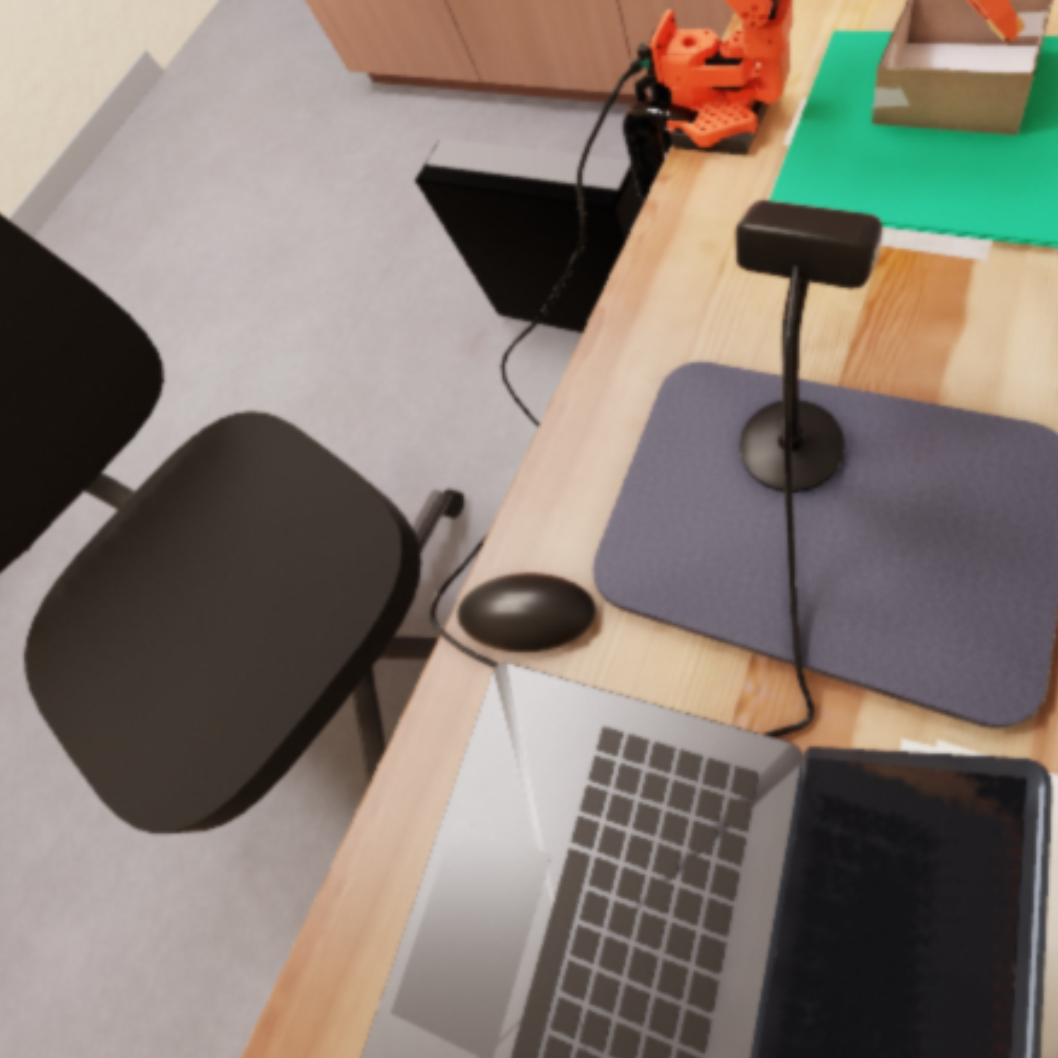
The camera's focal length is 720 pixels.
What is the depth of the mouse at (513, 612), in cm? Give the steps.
Actual span ≈ 10.5 cm
Edge pixels: (456, 612), (596, 612)
Span in the image = 596 - 456 = 140 px
Depth = focal length * actual span / span in the image = 720 * 10.5 / 140 = 54.0 cm
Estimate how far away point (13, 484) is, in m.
0.879
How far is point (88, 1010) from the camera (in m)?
1.213
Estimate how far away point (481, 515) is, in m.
1.437
